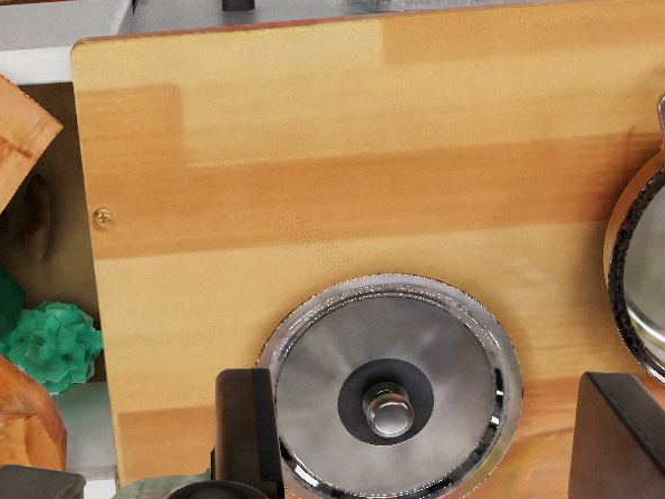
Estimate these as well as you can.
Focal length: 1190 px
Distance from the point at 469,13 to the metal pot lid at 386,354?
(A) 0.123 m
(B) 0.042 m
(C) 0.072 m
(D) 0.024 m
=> A
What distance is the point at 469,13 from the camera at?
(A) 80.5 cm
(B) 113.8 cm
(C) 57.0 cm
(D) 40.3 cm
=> D
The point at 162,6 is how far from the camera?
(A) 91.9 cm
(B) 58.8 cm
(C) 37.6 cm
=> B
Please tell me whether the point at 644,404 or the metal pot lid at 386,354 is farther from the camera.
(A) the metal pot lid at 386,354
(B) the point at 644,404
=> A
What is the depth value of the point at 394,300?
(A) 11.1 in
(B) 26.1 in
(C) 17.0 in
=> C
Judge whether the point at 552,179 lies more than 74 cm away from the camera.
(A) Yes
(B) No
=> B
